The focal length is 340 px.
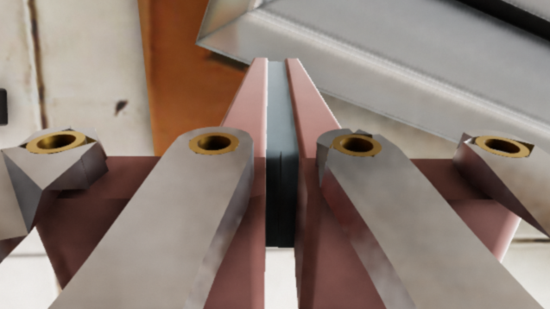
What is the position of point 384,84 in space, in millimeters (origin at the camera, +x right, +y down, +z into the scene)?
(45, -29, 138)

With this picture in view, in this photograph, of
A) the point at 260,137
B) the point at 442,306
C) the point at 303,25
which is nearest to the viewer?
the point at 442,306

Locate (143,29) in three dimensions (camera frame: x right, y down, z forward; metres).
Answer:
(-0.058, -0.055, 0.154)

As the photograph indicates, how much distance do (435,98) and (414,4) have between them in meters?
0.038

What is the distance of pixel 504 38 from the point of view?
136 mm

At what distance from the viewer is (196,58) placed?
0.156m

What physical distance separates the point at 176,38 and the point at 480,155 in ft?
0.471

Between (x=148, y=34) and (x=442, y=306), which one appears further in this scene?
(x=148, y=34)

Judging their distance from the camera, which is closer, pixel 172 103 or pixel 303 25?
pixel 303 25

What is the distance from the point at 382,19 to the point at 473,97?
0.161 ft

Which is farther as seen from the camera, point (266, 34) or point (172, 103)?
point (172, 103)

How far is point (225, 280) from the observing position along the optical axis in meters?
0.046

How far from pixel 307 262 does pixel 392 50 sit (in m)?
0.112

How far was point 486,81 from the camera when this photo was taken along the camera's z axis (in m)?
0.137

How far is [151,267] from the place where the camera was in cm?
2.4

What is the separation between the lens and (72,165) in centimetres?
3.7

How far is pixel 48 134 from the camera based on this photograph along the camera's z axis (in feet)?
0.141

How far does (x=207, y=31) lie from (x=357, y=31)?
58mm

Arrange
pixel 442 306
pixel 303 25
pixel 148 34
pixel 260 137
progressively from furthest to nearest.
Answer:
1. pixel 148 34
2. pixel 303 25
3. pixel 260 137
4. pixel 442 306

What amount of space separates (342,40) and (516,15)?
67 millimetres

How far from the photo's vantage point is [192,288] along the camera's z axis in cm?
2.3

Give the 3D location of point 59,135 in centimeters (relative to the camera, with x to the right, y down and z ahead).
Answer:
(-2.6, -0.2, 4.3)

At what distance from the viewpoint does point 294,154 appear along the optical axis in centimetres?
5.2
